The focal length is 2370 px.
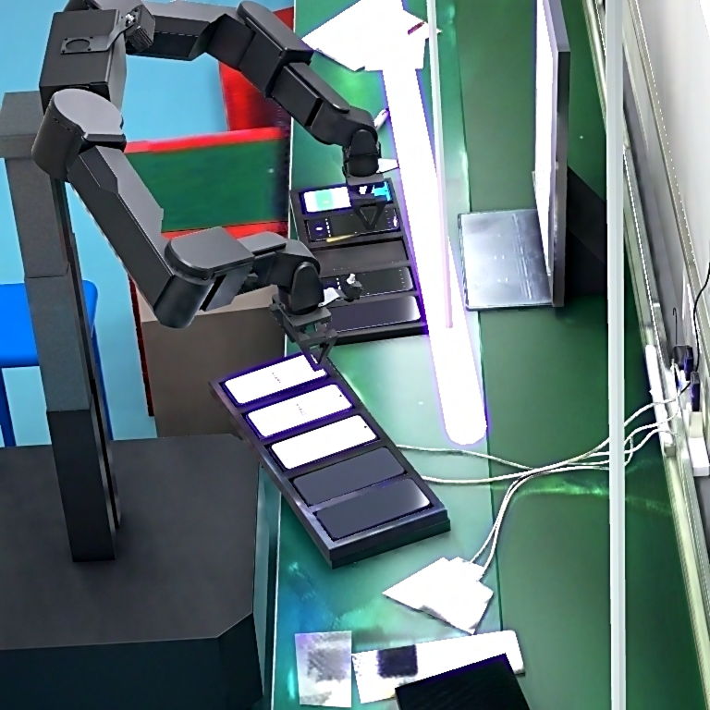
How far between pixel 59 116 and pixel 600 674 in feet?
3.94

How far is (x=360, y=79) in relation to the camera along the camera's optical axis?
4.86 metres

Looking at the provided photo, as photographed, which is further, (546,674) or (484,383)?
(484,383)

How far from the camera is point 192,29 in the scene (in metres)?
4.19

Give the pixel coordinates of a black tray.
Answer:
(360, 248)

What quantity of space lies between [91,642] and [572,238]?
1122 mm

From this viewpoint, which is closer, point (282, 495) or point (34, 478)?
point (282, 495)

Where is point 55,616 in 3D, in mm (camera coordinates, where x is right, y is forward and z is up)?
(-546, 4310, -475)

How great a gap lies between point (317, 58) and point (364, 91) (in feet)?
0.59

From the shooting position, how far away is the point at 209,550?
4433mm

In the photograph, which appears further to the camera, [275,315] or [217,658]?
[217,658]

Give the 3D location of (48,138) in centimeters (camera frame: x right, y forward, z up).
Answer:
(-48.0, 371.4, 34.0)

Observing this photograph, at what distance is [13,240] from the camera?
230.73 inches

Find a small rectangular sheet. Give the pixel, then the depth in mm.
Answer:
[315, 678], 3405 mm

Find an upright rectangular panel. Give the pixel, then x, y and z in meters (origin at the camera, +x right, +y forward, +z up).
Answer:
[556, 189], at (0.337, 3.952, 0.277)

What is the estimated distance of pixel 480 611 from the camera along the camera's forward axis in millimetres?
3493

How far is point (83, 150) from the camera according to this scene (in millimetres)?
3682

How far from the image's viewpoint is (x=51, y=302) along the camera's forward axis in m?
4.10

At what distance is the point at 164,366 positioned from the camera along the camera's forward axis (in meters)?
4.87

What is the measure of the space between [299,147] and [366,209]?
0.31 m
